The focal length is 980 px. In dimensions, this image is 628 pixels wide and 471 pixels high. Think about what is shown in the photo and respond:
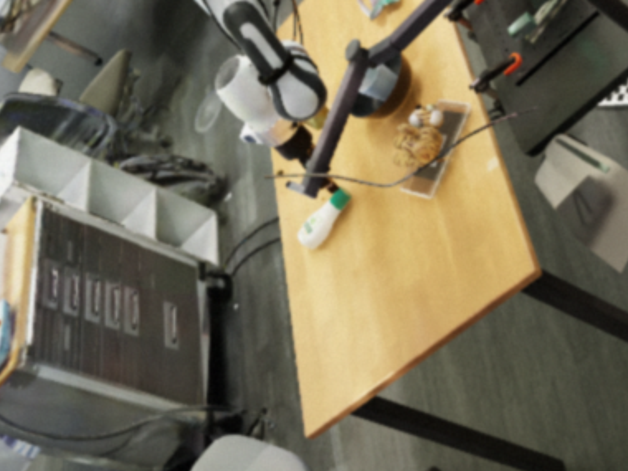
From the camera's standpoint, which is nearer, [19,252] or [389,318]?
[389,318]

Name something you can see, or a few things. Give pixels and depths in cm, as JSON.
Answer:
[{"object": "white dressing bottle", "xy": [313, 240], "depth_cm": 207.2}, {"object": "tiger plushie", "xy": [425, 118], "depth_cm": 184.0}]

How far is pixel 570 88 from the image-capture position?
1.66 meters

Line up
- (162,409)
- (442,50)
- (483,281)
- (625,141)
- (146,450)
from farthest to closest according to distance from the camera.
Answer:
(146,450) → (162,409) → (625,141) → (442,50) → (483,281)

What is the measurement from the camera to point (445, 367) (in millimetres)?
2747

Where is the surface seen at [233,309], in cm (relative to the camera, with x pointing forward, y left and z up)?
(379.6, 31.1, -28.9)

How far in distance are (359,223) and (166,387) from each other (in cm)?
144.7

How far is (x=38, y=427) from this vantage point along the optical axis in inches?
125.92

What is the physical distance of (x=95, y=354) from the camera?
122.65 inches

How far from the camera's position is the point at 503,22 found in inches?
72.97

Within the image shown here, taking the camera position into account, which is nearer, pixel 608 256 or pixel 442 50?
pixel 608 256

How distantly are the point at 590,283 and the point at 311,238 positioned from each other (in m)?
0.80

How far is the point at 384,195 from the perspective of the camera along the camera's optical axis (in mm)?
1979

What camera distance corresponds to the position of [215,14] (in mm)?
1660

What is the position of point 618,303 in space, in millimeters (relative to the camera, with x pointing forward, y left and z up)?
(2350, -736, -164)

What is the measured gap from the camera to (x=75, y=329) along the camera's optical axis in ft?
10.25

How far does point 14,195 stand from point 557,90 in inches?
93.41

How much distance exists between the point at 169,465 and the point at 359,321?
6.204 feet
